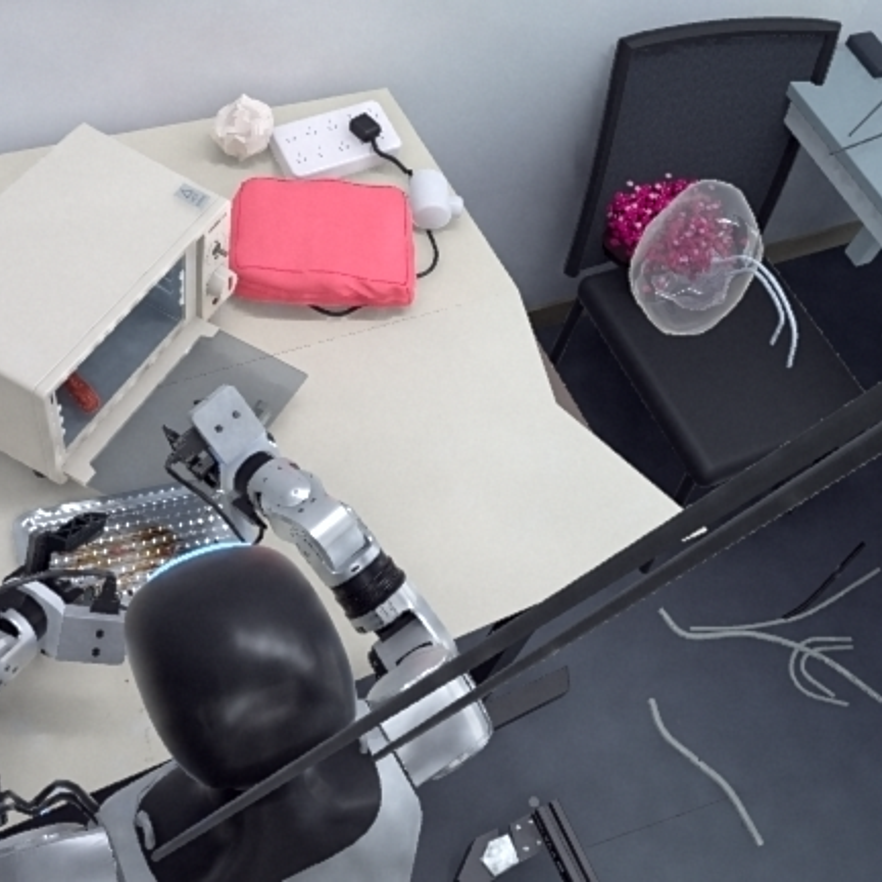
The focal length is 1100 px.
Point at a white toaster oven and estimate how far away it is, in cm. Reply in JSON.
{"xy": [29, 309], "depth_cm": 100.7}
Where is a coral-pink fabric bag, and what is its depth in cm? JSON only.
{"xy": [329, 217], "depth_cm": 129.2}
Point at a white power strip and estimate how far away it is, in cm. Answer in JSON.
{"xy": [337, 145], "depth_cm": 142.3}
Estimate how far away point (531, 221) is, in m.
2.031
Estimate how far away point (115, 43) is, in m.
1.292
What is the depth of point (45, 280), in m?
1.028
